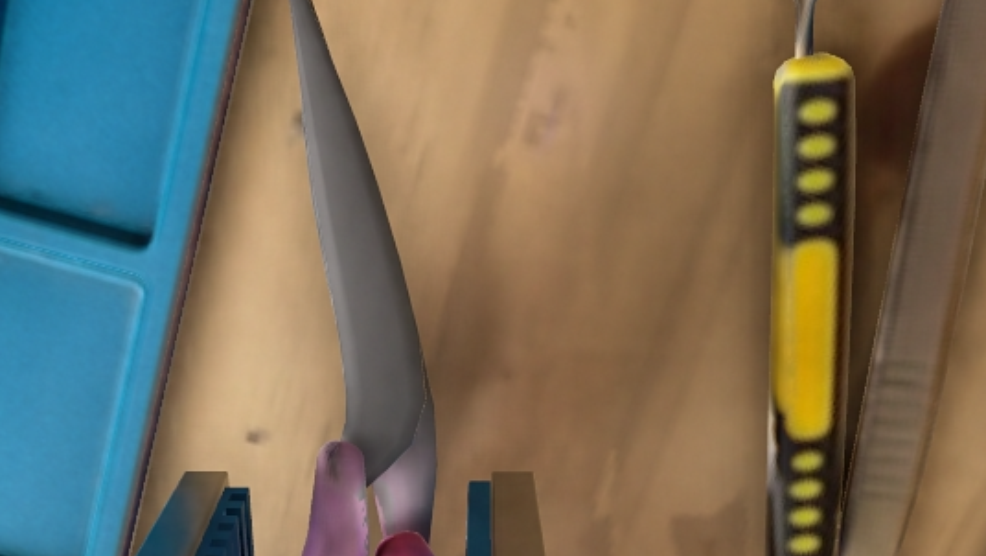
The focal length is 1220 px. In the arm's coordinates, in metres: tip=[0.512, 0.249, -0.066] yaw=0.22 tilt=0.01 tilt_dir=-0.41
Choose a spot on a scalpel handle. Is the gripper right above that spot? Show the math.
Scalpel handle: at (896, 446)
Where the gripper would land: (374, 473)
Error right in the picture ≈ 0.079 m
Error up in the picture ≈ 0.006 m
Picture right, in the arm's axes = (cos(yaw), sin(yaw)) = (cos(0.22), sin(0.22)) = (0.976, 0.218)
Picture up, in the arm's axes = (-sin(yaw), cos(yaw)) = (-0.218, 0.976)
Move = error right · picture right + error up · picture up = 0.079 · (0.976, 0.218) + 0.006 · (-0.218, 0.976) = (0.076, 0.023) m
Target = tip + move = (0.512, 0.249) + (0.076, 0.023) = (0.588, 0.272) m
Length of the move = √(0.076² + 0.023²) = 0.079 m
Lined up (within 0.02 m)? 0.079 ≥ 0.02, so no
